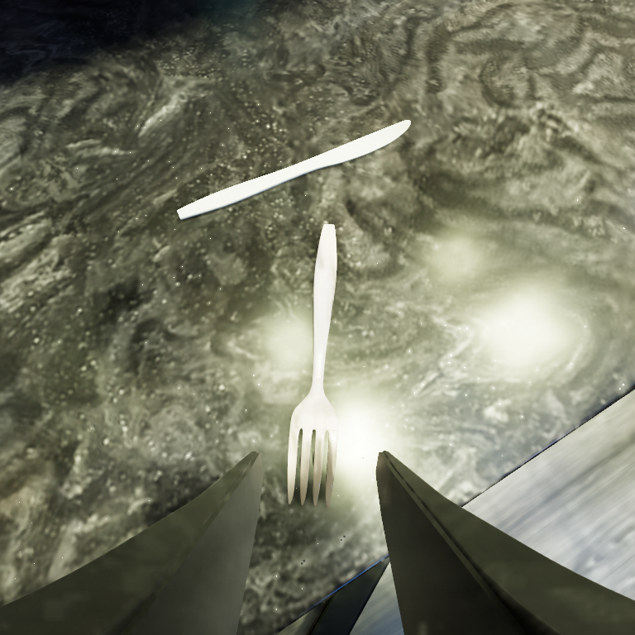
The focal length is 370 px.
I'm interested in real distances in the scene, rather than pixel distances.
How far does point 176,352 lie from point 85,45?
11.41 inches

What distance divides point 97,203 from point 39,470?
17.5cm

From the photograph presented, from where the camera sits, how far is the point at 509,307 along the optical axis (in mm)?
239

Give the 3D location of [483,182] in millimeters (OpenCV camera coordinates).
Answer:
(122, -100, 271)

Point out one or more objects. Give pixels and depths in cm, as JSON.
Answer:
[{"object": "white plastic utensil", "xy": [388, 132], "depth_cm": 28.2}, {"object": "white fork", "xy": [322, 412], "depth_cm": 20.4}]

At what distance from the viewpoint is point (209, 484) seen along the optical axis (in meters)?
0.203

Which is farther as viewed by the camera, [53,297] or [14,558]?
[53,297]

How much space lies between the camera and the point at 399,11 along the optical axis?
33.2 centimetres

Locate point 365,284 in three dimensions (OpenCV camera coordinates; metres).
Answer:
(0.031, -0.022, 0.243)

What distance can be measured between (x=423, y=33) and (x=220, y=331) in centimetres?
31.4

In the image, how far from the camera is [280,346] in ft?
0.751

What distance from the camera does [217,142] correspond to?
28.1 centimetres

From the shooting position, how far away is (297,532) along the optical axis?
196mm

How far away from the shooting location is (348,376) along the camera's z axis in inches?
8.78

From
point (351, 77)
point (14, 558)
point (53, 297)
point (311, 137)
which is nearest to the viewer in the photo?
point (14, 558)

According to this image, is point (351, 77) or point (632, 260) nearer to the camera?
point (632, 260)

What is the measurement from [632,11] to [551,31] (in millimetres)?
85

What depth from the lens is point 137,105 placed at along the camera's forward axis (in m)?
0.292
